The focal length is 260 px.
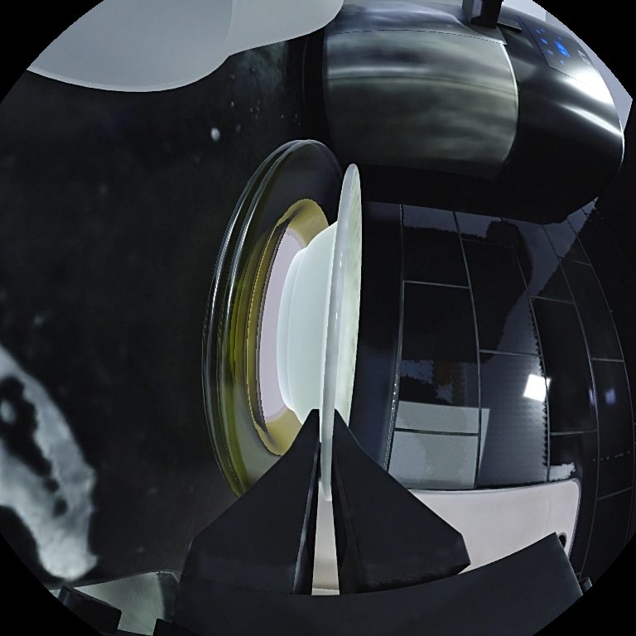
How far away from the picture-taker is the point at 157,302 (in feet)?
0.274

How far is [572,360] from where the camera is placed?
250 millimetres

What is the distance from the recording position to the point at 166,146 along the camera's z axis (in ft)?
0.234

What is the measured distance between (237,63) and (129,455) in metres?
0.189

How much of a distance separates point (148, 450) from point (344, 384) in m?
0.179

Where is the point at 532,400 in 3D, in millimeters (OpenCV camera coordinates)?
(269, 103, 243)

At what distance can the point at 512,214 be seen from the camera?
0.279 metres

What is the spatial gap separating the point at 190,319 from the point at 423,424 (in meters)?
0.263

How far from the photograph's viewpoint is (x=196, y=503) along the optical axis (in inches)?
4.08

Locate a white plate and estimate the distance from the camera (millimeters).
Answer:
(331,324), 73 millimeters

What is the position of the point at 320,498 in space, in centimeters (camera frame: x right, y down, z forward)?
(0.2, 15.0, 18.5)

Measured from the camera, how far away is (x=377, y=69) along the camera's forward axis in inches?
5.69

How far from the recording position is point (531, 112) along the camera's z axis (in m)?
0.120

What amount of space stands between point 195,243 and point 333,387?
8.0cm

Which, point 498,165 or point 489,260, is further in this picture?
point 489,260

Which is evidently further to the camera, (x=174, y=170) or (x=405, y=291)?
(x=405, y=291)

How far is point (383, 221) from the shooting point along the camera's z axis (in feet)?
1.384

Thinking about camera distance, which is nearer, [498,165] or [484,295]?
[498,165]
